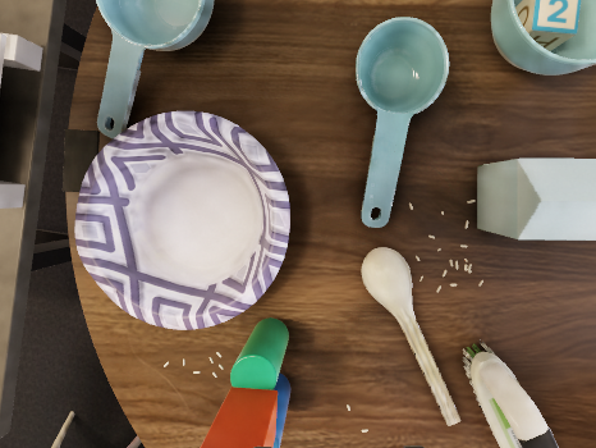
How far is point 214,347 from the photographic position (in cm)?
27.7

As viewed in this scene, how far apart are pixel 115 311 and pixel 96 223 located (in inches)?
3.26

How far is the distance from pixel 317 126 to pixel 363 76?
0.166 ft

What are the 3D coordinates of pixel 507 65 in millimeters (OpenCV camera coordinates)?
(164, -124, 229)

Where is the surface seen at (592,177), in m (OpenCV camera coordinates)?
(0.173, -0.028, 0.173)

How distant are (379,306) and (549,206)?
138 mm

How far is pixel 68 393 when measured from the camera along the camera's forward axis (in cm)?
152.9

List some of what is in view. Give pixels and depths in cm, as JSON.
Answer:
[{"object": "white box", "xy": [507, 204], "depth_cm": 20.0}, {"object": "green cylinder", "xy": [262, 351], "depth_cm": 21.5}, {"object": "white patterned bowl", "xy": [211, 215], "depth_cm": 26.5}]

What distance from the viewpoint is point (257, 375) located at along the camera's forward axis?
0.211 meters

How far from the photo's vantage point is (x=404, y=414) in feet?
0.872

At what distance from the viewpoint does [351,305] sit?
0.262 meters

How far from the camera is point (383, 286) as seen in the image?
24.7cm

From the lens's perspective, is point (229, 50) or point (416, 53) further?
point (229, 50)

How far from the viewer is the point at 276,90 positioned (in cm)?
25.1

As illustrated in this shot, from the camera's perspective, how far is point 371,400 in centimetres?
26.8

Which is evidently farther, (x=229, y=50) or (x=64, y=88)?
(x=64, y=88)

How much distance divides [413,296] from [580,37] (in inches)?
8.99

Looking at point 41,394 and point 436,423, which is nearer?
point 436,423
